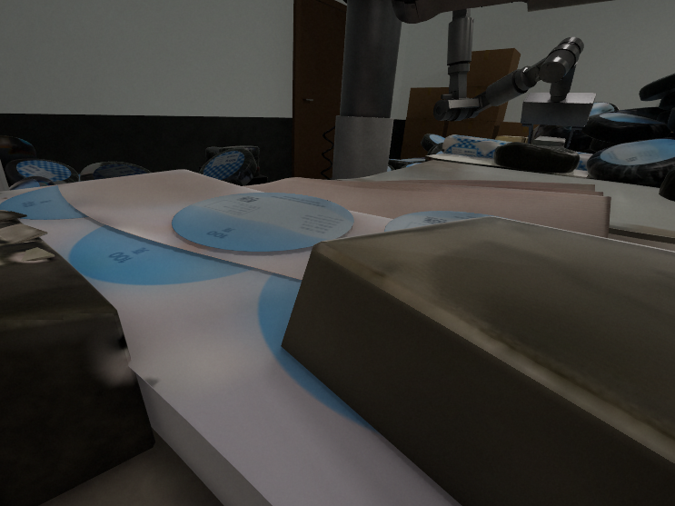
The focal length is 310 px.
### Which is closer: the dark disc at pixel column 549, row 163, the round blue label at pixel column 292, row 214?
the round blue label

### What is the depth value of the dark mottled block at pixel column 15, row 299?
93 mm

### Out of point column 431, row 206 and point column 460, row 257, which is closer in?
point column 460, row 257

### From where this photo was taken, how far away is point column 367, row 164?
818 mm

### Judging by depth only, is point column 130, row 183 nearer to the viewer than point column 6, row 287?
no

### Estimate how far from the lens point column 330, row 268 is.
108 mm

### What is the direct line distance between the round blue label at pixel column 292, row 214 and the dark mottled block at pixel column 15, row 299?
187 mm

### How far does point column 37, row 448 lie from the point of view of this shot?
102 mm

